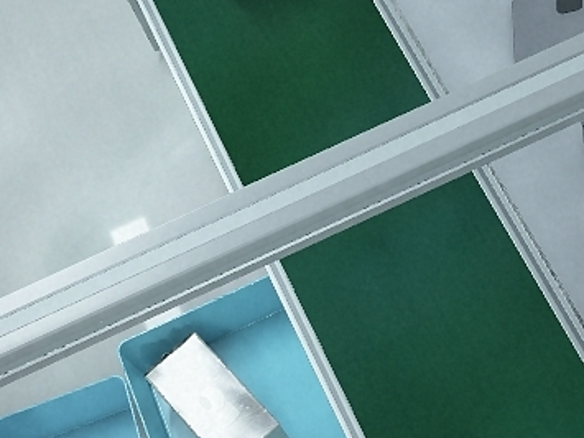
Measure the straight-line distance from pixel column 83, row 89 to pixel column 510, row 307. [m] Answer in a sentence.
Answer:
A straight line from pixel column 83, row 89 to pixel column 510, row 307 would be 0.78 m long.
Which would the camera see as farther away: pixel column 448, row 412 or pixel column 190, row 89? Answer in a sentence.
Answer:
Given pixel column 448, row 412 and pixel column 190, row 89, the farther one from the lens is pixel column 190, row 89.
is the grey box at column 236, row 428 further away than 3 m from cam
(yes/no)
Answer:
No.
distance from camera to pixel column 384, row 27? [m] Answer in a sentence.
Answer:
Pixel column 384, row 27 sits 1.91 m from the camera.
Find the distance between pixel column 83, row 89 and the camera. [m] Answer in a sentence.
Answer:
In camera coordinates, pixel column 83, row 89 has a depth of 2.18 m.
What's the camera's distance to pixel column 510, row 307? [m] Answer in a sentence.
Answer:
Pixel column 510, row 307 appears at a camera distance of 1.72 m.
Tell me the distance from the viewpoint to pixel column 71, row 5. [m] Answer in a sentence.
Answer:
The camera is separated from pixel column 71, row 5 by 2.25 m.
